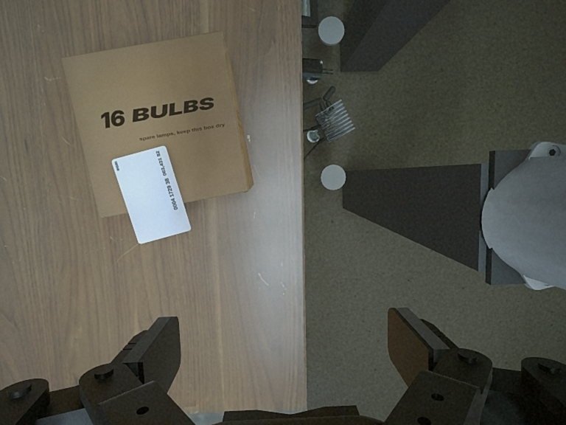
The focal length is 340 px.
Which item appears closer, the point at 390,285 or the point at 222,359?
the point at 222,359

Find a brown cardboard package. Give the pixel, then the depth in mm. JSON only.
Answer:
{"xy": [112, 118], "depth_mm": 325}

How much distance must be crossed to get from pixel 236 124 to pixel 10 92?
0.291 meters

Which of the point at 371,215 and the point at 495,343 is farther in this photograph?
the point at 495,343

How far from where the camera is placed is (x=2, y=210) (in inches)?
16.46

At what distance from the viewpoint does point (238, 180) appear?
0.337 metres

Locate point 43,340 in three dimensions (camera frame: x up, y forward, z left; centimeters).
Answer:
(-16.3, 43.7, 30.7)

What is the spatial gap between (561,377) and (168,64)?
1.136ft

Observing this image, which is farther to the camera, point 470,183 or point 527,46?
point 527,46

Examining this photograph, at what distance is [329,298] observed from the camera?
4.416ft

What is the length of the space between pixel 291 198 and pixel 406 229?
0.354 m

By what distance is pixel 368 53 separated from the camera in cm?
106.5

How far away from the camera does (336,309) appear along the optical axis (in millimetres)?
1352

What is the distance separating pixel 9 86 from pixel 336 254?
1.111m

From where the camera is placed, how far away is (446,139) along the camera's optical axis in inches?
50.92

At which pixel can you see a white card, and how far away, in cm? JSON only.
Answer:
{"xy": [168, 216], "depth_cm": 33.6}

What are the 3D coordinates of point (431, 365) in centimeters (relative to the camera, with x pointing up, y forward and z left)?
(-4.6, 10.4, -4.5)

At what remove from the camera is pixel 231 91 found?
1.074 feet

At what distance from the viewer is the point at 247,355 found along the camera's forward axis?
448 mm
